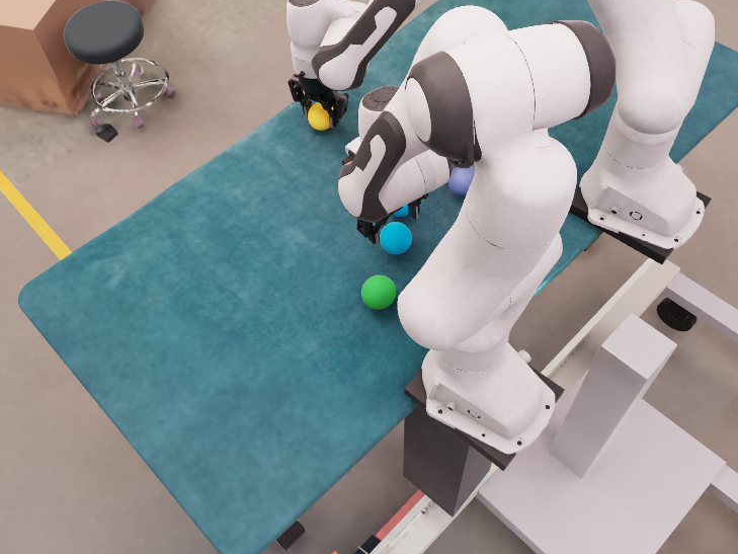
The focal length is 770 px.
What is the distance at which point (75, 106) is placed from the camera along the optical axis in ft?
8.740

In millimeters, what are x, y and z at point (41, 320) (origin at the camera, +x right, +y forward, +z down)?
(-639, 1450, 85)

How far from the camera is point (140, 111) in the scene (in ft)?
8.848

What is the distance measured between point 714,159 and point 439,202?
134.0 centimetres

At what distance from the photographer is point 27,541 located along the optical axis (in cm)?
194.4

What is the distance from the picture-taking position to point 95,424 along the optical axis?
2.098m

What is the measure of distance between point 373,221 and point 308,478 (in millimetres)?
447

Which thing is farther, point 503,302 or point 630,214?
point 630,214

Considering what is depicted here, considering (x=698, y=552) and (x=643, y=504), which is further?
(x=698, y=552)

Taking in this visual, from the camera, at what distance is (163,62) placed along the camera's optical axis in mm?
2825

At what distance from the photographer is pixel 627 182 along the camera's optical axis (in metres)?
1.424

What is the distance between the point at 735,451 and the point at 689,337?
312 millimetres

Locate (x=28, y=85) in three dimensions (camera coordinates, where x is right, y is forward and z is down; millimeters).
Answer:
(-1214, 2598, -683)

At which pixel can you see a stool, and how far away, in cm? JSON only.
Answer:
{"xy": [108, 29], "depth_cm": 234.2}

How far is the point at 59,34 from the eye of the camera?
246.8cm

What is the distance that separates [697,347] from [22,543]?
1.846 meters

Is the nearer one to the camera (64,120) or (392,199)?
(392,199)

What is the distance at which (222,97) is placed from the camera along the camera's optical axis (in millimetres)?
2718
